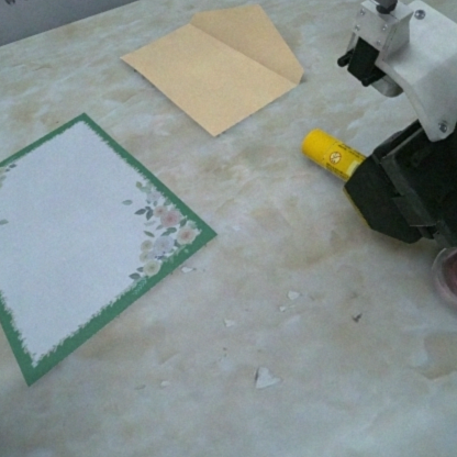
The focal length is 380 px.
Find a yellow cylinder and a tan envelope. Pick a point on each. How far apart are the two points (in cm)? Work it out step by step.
Yellow cylinder: pixel (318, 138), depth ≈ 31.6 cm
Tan envelope: pixel (229, 46), depth ≈ 47.5 cm
Offset in the image plane ≈ 16.2 cm
Depth offset = 47.5 − 31.6 = 15.9 cm
Distance = √(offset in the image plane² + depth offset²) = √(16.2² + 15.9²) = 22.7 cm
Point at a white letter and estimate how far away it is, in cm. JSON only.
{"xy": [46, 278], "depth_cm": 30.6}
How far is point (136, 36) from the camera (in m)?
0.534
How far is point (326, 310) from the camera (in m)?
0.253
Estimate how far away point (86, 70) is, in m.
0.500
